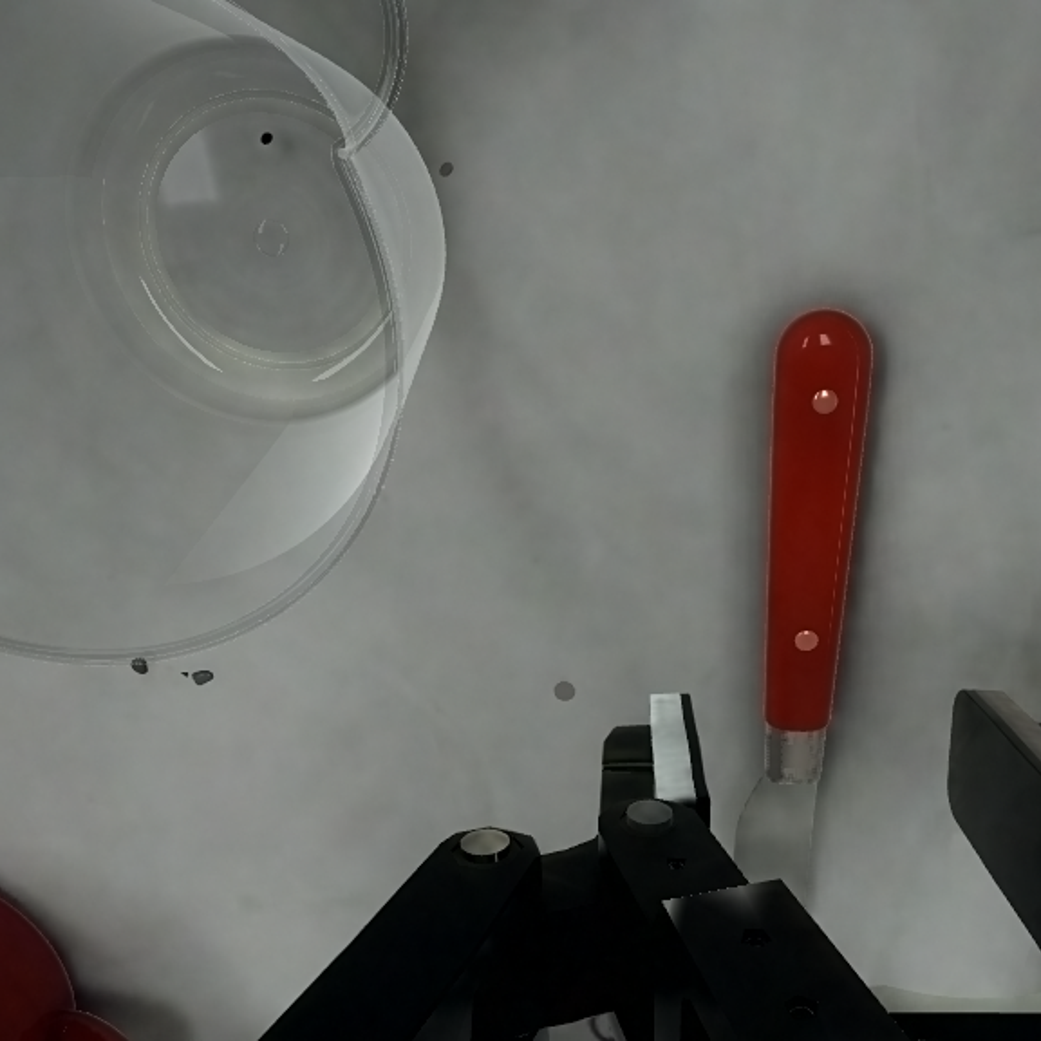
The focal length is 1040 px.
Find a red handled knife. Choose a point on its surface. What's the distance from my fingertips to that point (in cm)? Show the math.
Where the fingertips would meet: at (817, 748), depth ≈ 16.6 cm
Red handled knife: at (817, 463), depth ≈ 19.4 cm
Ahead = object depth − fingertip depth = 19.4 − 16.6 = 2.8 cm
Right of the fingertips ≈ 0.6 cm
Down from the fingertips ≈ -4.7 cm
Total distance = √(ahead² + right² + down²) = √(2.8² + 0.6² + (-4.7)²) = 5.5 cm
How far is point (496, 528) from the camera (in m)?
0.211
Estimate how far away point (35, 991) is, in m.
0.240
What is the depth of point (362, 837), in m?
0.240
